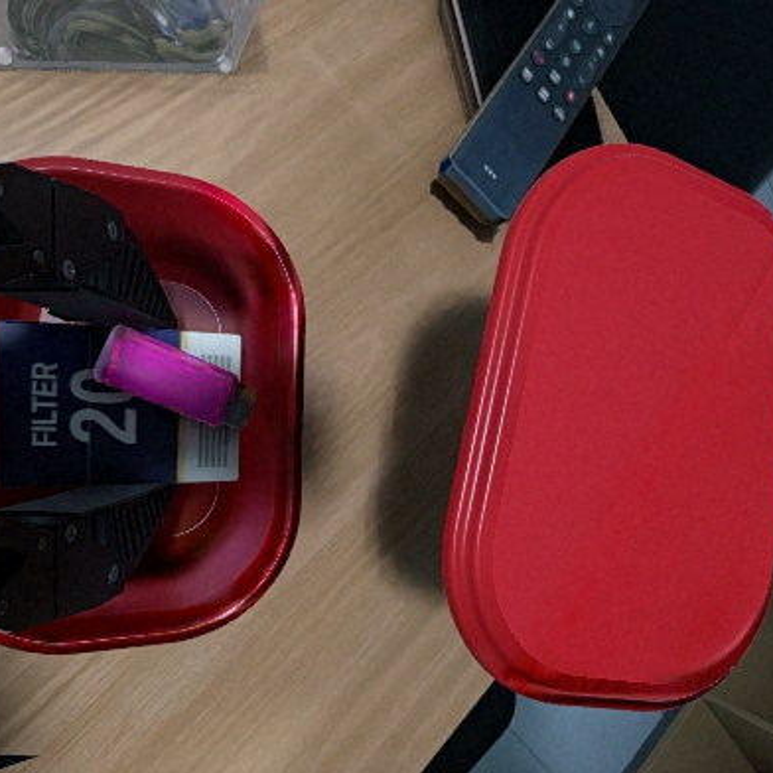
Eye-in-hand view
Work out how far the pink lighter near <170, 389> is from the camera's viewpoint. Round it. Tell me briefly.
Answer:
Approximately 18 centimetres.
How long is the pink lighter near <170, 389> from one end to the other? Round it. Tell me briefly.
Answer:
Looks like 6 centimetres.
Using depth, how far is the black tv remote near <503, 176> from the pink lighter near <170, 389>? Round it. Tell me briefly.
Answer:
Close to 19 centimetres.
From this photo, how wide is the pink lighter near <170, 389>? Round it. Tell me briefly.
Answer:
About 2 centimetres across.
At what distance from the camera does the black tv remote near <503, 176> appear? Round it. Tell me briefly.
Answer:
25 centimetres from the camera.
